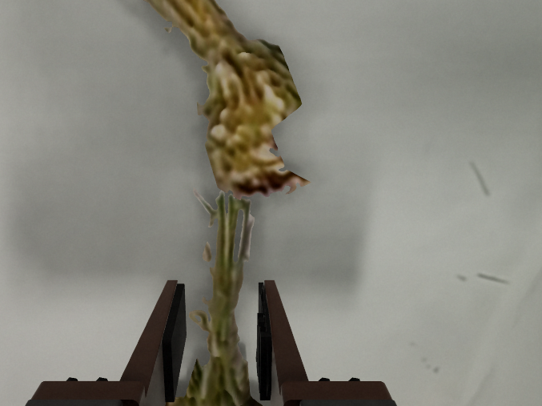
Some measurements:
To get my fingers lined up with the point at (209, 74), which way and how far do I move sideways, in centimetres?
left 0.4cm
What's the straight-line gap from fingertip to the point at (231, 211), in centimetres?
4.2cm
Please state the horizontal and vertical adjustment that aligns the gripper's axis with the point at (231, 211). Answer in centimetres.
right 0.4cm and up 3.6cm
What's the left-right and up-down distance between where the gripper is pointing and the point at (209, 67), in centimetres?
left 0.4cm and up 9.8cm
